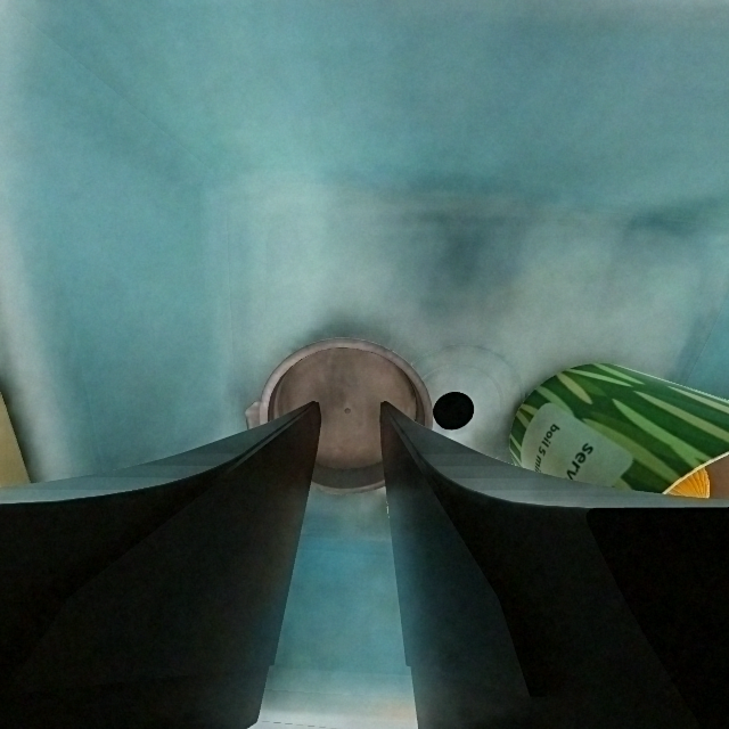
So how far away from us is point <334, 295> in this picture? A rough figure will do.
Point <334, 295> sits about 10 cm away.
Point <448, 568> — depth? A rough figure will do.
3 cm, roughly.
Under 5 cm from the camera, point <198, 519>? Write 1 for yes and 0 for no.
1
